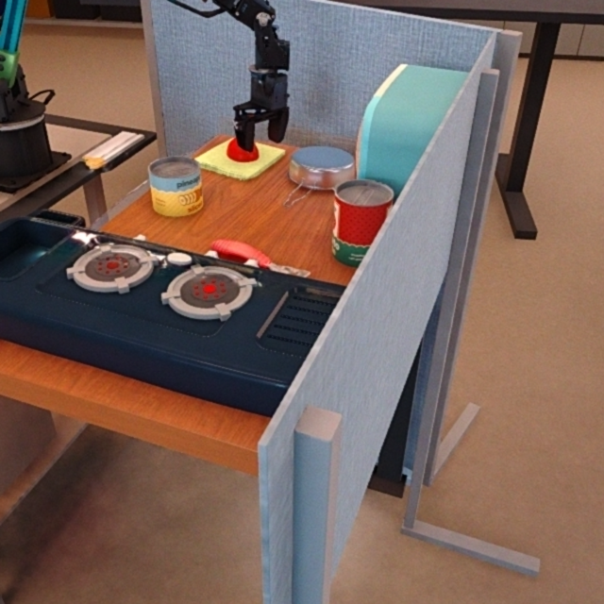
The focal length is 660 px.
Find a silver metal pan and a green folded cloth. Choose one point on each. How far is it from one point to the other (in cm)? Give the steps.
Silver metal pan: at (340, 168), depth ≈ 90.8 cm
Green folded cloth: at (215, 162), depth ≈ 97.4 cm
Offset in the image plane ≈ 18.1 cm
Depth offset = 97.4 − 90.8 = 6.6 cm
Straight-line distance = √(offset in the image plane² + depth offset²) = √(18.1² + 6.6²) = 19.3 cm
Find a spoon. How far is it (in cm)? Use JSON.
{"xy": [241, 248], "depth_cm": 76.2}
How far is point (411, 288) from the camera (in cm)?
61.7
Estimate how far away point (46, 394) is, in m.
0.605
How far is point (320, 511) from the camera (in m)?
0.345
